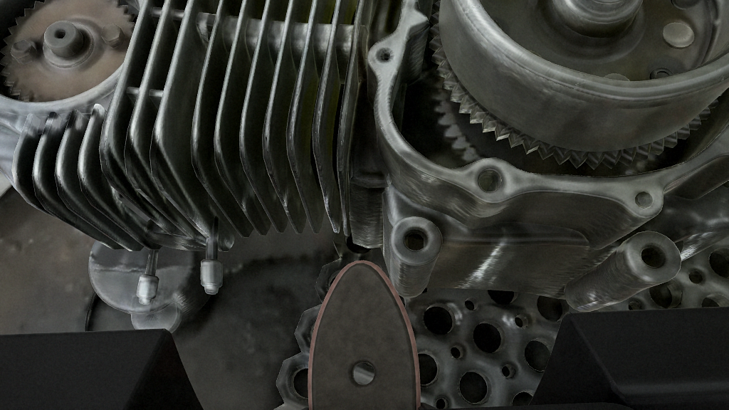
<question>Estimate how far the flat paintbrush at (342, 325) lies from the point at (66, 139) in the physical scene. In inches, please.</question>
<answer>6.4 inches</answer>
<question>Find the depth of the point at (45, 203). In inches, please.</question>
<answer>9.7 inches</answer>
<question>Using depth, how far is the point at (81, 148) from the point at (393, 395)? In inches, please.</question>
<answer>6.8 inches</answer>
<question>How far away does the flat paintbrush at (342, 325) sit from the point where this was shot? In inches, please.</question>
<answer>6.0 inches</answer>
